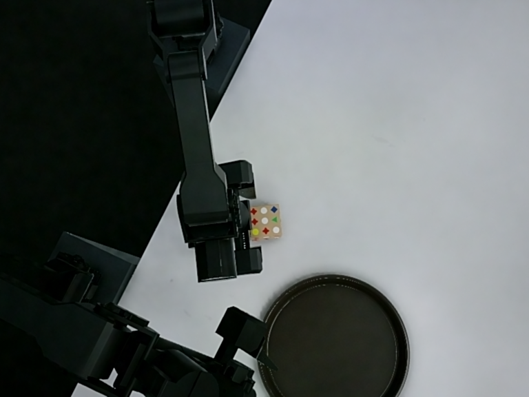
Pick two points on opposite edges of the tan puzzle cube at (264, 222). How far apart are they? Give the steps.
Real size: about 6.3 cm
Edge pixels: (263, 205), (266, 239)
Apparent size = sqrt((266 - 263)^2 + (239 - 205)^2) = 34 px
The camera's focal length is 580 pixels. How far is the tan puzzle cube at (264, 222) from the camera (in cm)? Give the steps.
Depth = focal length * real size / apparent size = 580 * 6.3 / 34 = 107.5 cm
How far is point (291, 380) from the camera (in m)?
1.03
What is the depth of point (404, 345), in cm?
103.2
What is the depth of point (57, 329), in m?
0.58
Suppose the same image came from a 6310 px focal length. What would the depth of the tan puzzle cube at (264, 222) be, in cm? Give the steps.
Depth = focal length * real size / apparent size = 6310 * 6.3 / 34 = 1169.2 cm
